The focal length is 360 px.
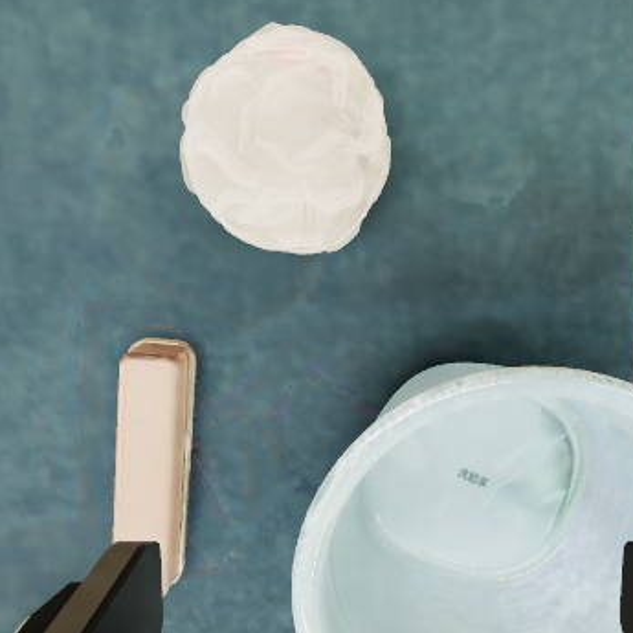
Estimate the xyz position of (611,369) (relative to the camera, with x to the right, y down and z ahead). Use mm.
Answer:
(234, 33, 268)

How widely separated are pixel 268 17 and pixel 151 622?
1.005 ft

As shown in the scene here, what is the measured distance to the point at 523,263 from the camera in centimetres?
25.2

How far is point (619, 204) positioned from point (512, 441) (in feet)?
0.65

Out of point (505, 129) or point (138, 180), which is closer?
point (505, 129)

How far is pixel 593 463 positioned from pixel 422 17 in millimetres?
360

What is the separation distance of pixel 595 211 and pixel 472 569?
0.986ft

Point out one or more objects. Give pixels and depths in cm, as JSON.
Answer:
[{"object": "bath puff", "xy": [266, 99], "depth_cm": 15.8}, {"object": "pink case", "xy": [142, 470], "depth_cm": 30.3}]

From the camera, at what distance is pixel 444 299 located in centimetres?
26.7

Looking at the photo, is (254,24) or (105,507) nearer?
(254,24)

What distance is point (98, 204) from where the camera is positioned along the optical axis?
0.907 feet

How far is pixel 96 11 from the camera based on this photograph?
23.5cm

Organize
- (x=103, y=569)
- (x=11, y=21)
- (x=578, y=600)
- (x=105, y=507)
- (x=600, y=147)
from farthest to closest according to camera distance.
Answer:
(x=105, y=507) → (x=578, y=600) → (x=11, y=21) → (x=600, y=147) → (x=103, y=569)

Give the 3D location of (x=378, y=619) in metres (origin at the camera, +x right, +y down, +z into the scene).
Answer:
(0.050, 0.195, 0.291)

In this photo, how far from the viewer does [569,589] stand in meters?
0.30

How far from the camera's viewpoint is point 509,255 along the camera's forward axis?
9.91 inches

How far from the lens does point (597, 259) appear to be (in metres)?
0.24

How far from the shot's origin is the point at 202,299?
0.29 m
